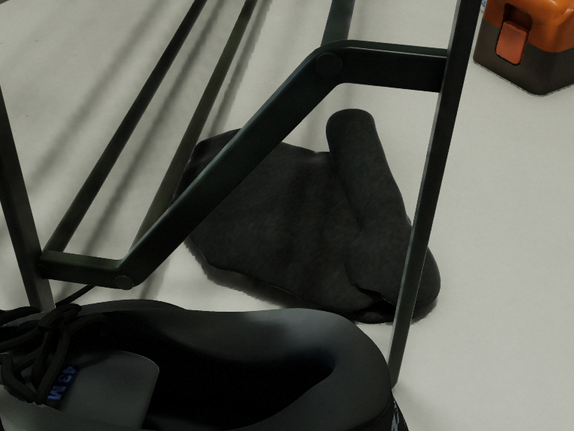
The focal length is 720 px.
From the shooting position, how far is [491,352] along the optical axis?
36.7cm

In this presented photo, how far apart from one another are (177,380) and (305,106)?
0.130m

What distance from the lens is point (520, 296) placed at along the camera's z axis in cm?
39.8

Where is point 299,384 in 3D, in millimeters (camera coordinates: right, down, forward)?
(5, 67, 290)

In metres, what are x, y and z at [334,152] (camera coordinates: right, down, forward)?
(0.028, -0.037, 0.434)

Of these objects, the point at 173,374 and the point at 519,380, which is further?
the point at 519,380

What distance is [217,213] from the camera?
0.404 m

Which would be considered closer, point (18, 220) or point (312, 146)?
point (18, 220)

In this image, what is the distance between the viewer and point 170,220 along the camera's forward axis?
0.996 ft

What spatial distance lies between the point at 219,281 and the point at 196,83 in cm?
21.4

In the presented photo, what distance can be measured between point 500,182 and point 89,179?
0.855 feet

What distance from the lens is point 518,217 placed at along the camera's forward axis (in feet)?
1.471

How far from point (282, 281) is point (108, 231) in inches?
4.63

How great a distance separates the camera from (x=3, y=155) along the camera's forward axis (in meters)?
0.288

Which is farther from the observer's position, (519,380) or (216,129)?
(216,129)

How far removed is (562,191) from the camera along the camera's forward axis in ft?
1.544

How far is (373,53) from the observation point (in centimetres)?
24.1

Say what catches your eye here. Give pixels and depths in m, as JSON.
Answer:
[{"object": "black wire rack", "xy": [304, 80], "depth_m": 0.251}]
